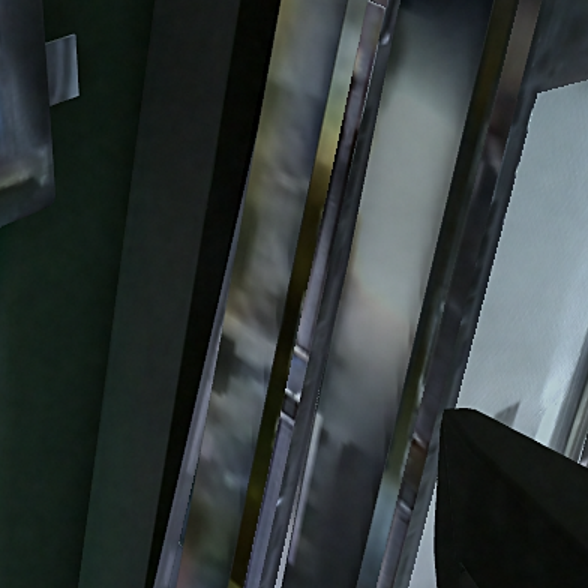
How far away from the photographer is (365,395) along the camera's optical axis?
0.775 ft

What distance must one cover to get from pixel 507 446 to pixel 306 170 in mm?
143

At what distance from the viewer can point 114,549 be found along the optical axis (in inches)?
12.22

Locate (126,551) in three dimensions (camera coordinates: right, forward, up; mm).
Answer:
(-39, 307, -60)

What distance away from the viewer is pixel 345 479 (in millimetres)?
246

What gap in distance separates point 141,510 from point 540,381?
9.9cm

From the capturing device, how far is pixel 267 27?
0.249 metres

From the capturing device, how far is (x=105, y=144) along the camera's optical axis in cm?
26.5

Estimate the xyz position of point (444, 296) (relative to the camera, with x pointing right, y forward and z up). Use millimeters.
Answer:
(24, 213, 0)

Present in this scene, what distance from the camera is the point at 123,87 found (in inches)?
10.30

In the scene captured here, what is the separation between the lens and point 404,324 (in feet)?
0.738

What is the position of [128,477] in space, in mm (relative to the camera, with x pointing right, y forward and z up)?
(-38, 300, -42)

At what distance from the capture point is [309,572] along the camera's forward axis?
0.855 feet

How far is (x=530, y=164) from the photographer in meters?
0.212
